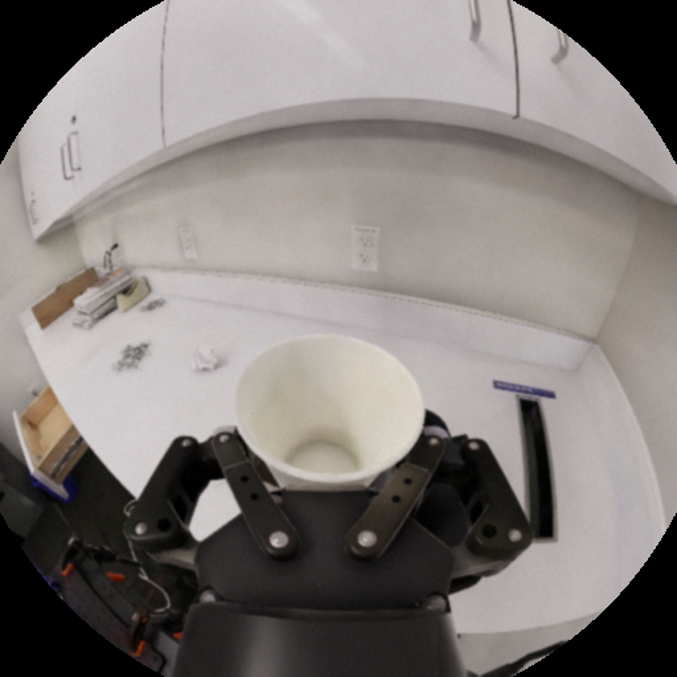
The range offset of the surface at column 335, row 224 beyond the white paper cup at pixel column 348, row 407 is 39.0 cm.
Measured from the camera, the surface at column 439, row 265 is 53.7 cm away.
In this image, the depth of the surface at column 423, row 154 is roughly 40.9 cm.
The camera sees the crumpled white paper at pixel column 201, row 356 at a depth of 53.3 cm.
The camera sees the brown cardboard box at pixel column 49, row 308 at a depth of 75.9 cm.
